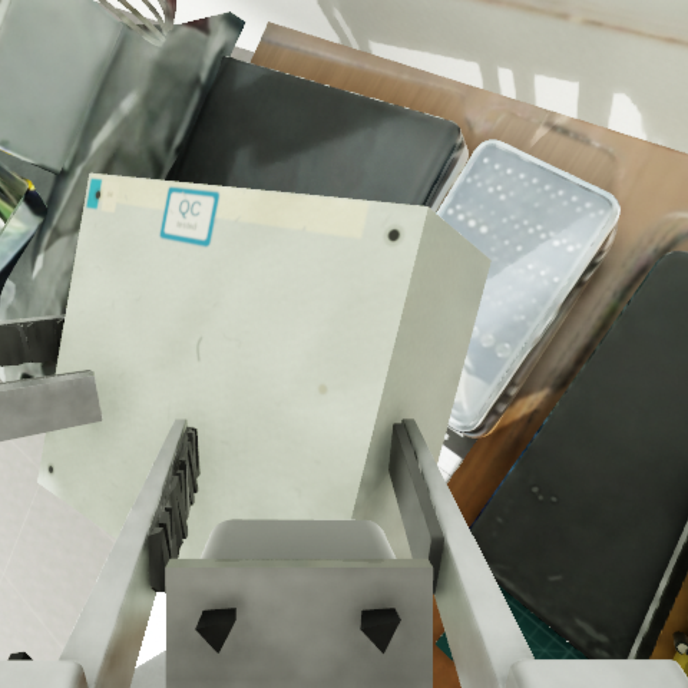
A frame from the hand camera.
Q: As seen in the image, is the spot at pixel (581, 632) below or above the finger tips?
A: below
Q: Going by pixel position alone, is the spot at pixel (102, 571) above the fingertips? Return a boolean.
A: false
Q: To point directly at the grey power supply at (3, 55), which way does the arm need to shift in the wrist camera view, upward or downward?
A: up
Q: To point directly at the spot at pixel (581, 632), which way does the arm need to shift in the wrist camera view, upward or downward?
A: down
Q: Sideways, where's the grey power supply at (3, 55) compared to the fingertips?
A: left by 21.1 centimetres
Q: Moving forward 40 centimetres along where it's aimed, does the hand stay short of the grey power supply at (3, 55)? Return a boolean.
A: false
